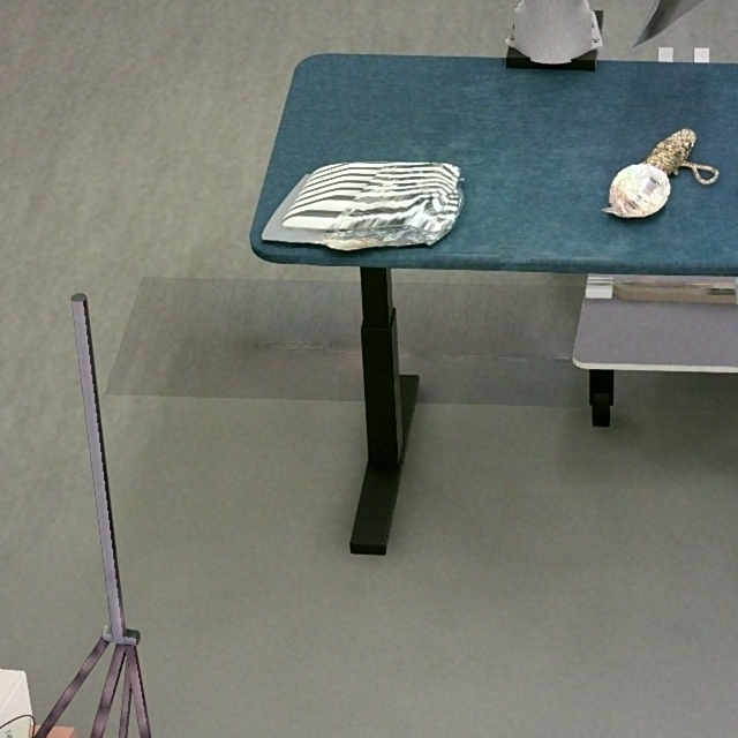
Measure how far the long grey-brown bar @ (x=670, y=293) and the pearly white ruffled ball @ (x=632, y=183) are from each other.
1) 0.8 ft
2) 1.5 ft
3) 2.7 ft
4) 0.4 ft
3
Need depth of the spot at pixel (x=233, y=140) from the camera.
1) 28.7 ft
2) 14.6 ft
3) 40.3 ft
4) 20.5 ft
4
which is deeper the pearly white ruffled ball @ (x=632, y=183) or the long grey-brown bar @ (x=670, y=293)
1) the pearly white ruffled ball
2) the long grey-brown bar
2
